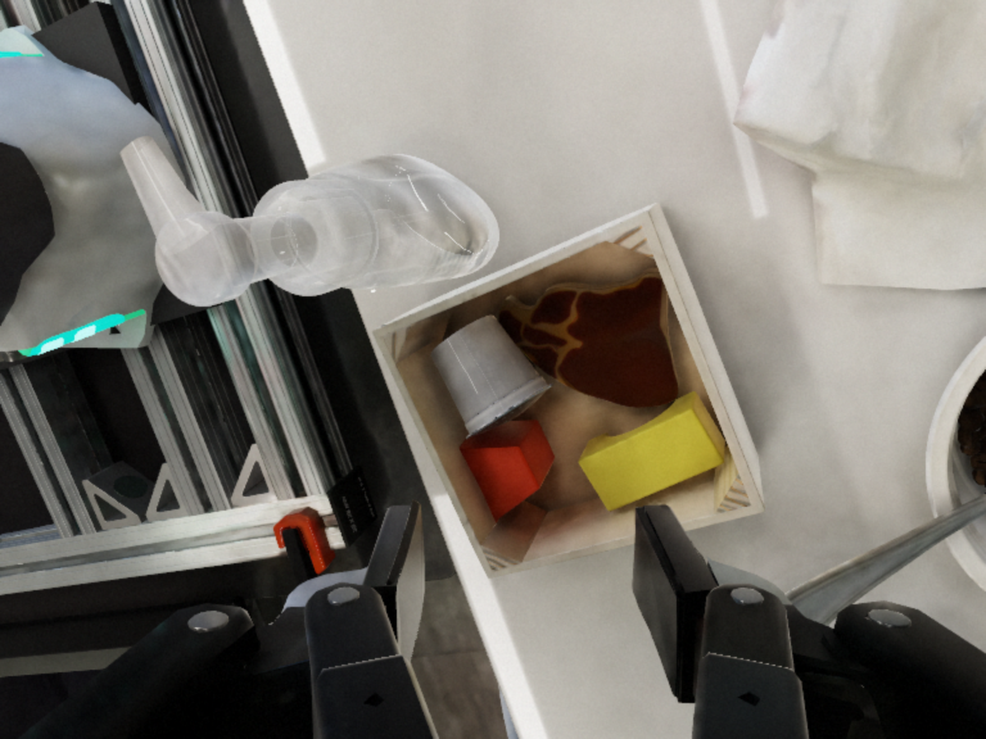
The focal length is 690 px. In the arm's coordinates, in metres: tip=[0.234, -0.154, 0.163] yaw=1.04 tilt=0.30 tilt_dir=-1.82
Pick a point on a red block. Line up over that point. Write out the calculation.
Red block: at (515, 448)
Going straight down, the gripper lands at: (622, 340)
Offset right in the picture: about -0.045 m
Offset up in the picture: about -0.050 m
Picture right, in the arm's axes = (cos(yaw), sin(yaw)) = (cos(1.04), sin(1.04)) = (0.506, 0.862)
Picture up, in the arm's axes = (-sin(yaw), cos(yaw)) = (-0.862, 0.506)
Move = offset right * picture right + offset up * picture up = -0.045 * (0.506, 0.862) + (-0.050) * (-0.862, 0.506) = (0.020, -0.064) m
Target = tip + move = (0.234, -0.154) + (0.020, -0.064) = (0.254, -0.218) m
Distance to move = sqrt(0.020^2 + (-0.064)^2) = 0.067 m
Lined up before moving (within 0.02 m)? 0.067 >= 0.02, so no
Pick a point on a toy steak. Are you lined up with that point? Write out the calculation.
Toy steak: at (568, 327)
Going straight down, the gripper lands at: (622, 340)
Offset right in the picture: about -0.027 m
Offset up in the picture: about 0.004 m
Picture right, in the arm's axes = (cos(yaw), sin(yaw)) = (cos(1.04), sin(1.04)) = (0.506, 0.862)
Picture up, in the arm's axes = (-sin(yaw), cos(yaw)) = (-0.862, 0.506)
Move = offset right * picture right + offset up * picture up = -0.027 * (0.506, 0.862) + 0.004 * (-0.862, 0.506) = (-0.017, -0.021) m
Target = tip + move = (0.234, -0.154) + (-0.017, -0.021) = (0.217, -0.175) m
Distance to move = sqrt((-0.017)^2 + (-0.021)^2) = 0.027 m
Lined up (within 0.02 m)? 0.027 >= 0.02, so no
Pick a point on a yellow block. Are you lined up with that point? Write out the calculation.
Yellow block: at (657, 456)
Going straight down, the gripper lands at: (622, 340)
Offset right in the picture: about 0.021 m
Offset up in the picture: about -0.049 m
Picture right, in the arm's axes = (cos(yaw), sin(yaw)) = (cos(1.04), sin(1.04)) = (0.506, 0.862)
Picture up, in the arm's axes = (-sin(yaw), cos(yaw)) = (-0.862, 0.506)
Move = offset right * picture right + offset up * picture up = 0.021 * (0.506, 0.862) + (-0.049) * (-0.862, 0.506) = (0.053, -0.007) m
Target = tip + move = (0.234, -0.154) + (0.053, -0.007) = (0.287, -0.161) m
Distance to move = sqrt(0.053^2 + (-0.007)^2) = 0.053 m
Lined up (within 0.02 m)? 0.053 >= 0.02, so no
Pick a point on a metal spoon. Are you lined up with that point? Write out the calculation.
Metal spoon: at (821, 593)
Going straight down, the gripper lands at: (622, 340)
Offset right in the picture: about 0.087 m
Offset up in the picture: about -0.075 m
Picture right, in the arm's axes = (cos(yaw), sin(yaw)) = (cos(1.04), sin(1.04)) = (0.506, 0.862)
Picture up, in the arm's axes = (-sin(yaw), cos(yaw)) = (-0.862, 0.506)
Move = offset right * picture right + offset up * picture up = 0.087 * (0.506, 0.862) + (-0.075) * (-0.862, 0.506) = (0.109, 0.037) m
Target = tip + move = (0.234, -0.154) + (0.109, 0.037) = (0.343, -0.117) m
Distance to move = sqrt(0.109^2 + 0.037^2) = 0.115 m
Lined up (within 0.02 m)? 0.115 >= 0.02, so no
